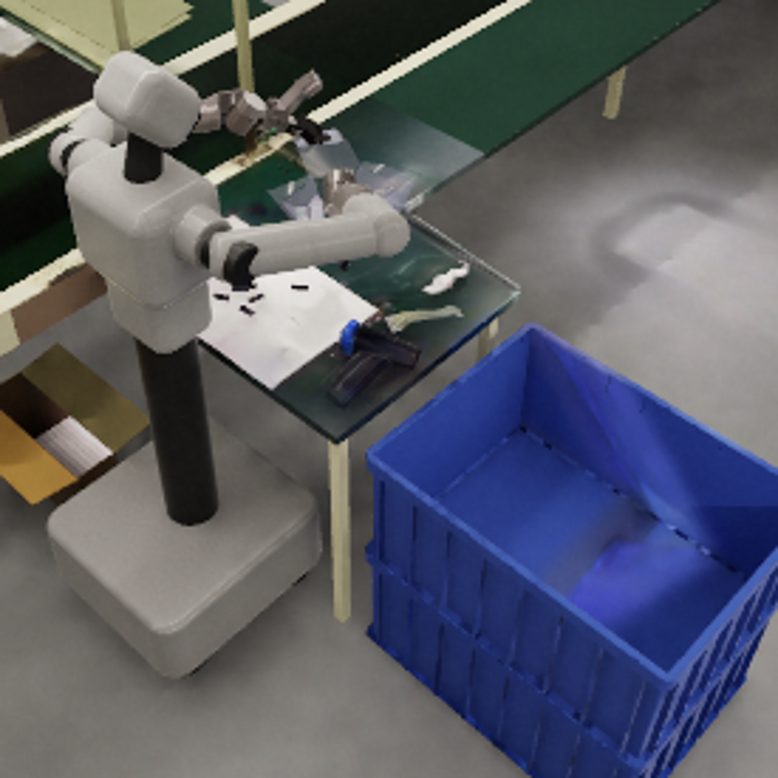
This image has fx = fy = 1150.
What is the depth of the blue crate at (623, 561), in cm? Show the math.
True span ≈ 79.6 cm
Opposite edges: (435, 396), (743, 644)
Apparent span = √((743 - 435)² + (644 - 396)²) = 395 px
Depth = focal length · true span / apparent span = 1150 · 79.6 / 395 = 231.7 cm
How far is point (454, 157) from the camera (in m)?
3.004
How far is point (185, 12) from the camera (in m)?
3.565
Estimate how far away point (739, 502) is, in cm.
242.5
